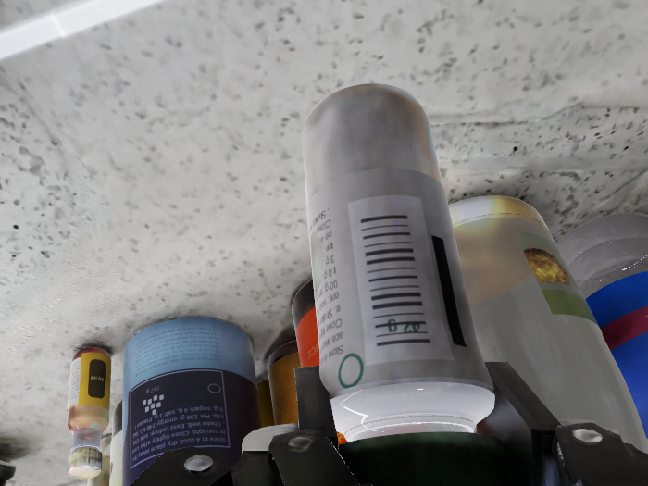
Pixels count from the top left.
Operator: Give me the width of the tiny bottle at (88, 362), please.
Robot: around 0.024 m
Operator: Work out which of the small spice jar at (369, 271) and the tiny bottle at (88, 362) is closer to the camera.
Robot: the small spice jar
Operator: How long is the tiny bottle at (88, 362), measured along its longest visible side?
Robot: around 0.078 m
